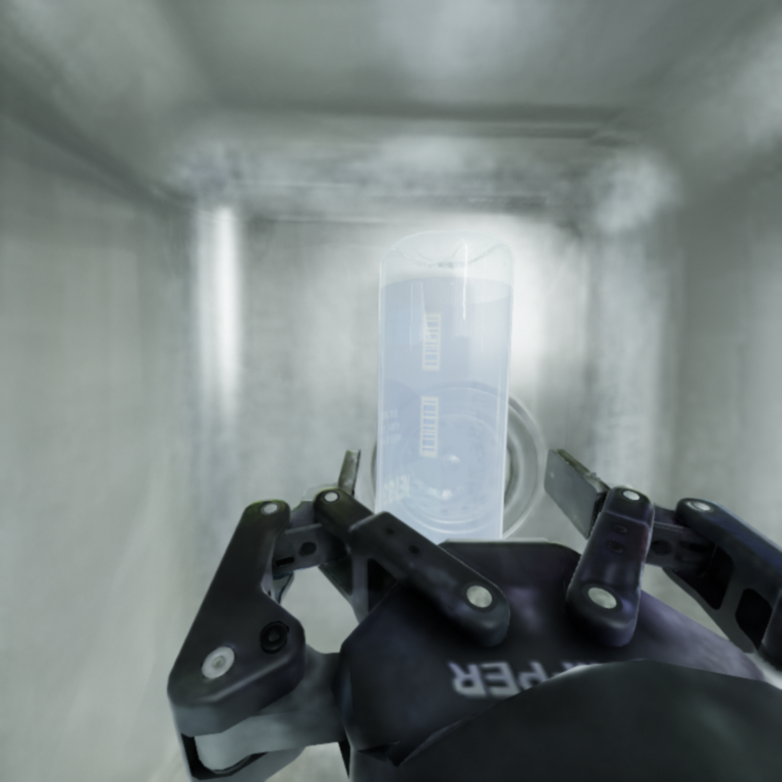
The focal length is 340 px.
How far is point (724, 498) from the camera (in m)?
0.165
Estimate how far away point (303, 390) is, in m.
0.224
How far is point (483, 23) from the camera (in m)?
0.130
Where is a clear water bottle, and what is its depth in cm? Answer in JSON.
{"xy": [423, 325], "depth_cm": 15.7}
